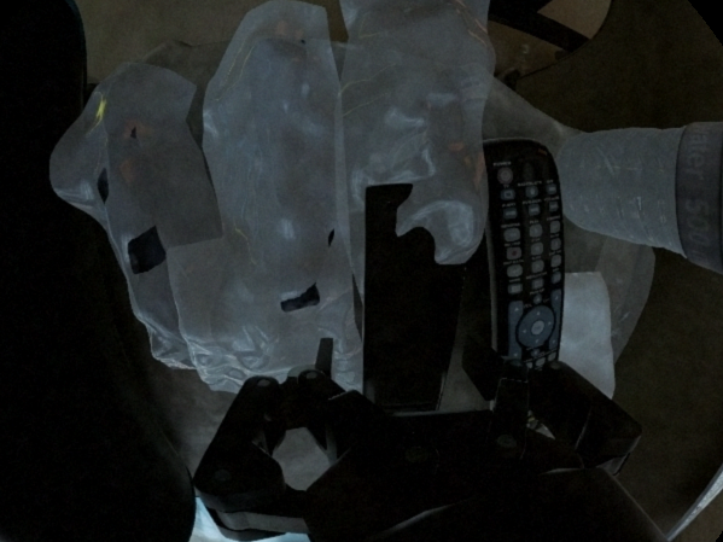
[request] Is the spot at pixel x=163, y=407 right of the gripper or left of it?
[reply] Left, I think.
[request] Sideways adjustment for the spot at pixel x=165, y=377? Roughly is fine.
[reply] That's 16 centimeters to the left.
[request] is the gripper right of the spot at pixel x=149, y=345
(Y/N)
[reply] Y
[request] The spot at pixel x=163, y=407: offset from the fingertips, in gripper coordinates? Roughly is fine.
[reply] Go 18 centimeters to the left, 7 centimeters down and 1 centimeter forward.
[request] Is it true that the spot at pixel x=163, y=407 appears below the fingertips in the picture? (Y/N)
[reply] Y.
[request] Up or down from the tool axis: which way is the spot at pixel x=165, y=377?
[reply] It's down in the gripper's frame.
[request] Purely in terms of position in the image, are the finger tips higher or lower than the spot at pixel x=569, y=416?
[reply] In the image, the finger tips appear higher than the spot at pixel x=569, y=416.
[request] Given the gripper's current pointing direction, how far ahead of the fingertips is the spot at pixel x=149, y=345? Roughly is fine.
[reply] About 1 centimeter.
